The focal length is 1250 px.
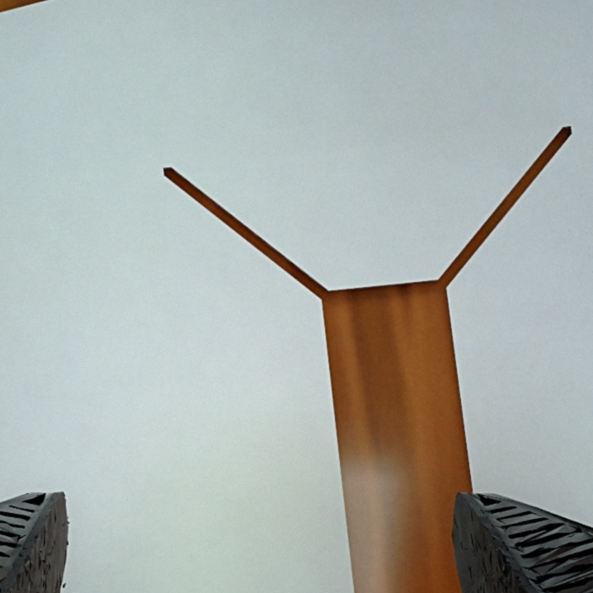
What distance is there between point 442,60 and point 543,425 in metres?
0.080

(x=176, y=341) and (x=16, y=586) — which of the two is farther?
(x=176, y=341)

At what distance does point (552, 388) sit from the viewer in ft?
0.833

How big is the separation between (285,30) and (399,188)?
42 millimetres

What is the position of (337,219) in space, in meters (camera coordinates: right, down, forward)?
(0.009, -0.016, 0.261)

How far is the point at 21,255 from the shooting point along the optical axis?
0.258m

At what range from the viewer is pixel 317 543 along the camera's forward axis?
24.6cm

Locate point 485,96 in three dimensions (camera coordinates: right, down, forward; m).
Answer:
(0.040, -0.042, 0.268)

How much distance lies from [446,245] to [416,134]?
25mm

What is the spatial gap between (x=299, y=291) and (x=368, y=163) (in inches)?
1.22

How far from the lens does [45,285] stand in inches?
10.10

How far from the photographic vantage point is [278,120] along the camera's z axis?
26.6 centimetres

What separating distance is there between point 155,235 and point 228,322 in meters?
0.024

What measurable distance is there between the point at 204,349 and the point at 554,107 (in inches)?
3.52

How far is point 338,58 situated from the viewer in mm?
269

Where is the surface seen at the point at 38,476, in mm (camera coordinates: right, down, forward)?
(-52, 36, 247)

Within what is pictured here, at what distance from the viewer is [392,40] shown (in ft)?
0.886

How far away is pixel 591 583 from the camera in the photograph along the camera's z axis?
0.155m

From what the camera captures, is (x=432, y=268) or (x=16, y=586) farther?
(x=432, y=268)

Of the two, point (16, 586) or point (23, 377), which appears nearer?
point (16, 586)

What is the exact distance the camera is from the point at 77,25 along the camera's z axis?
10.61 inches
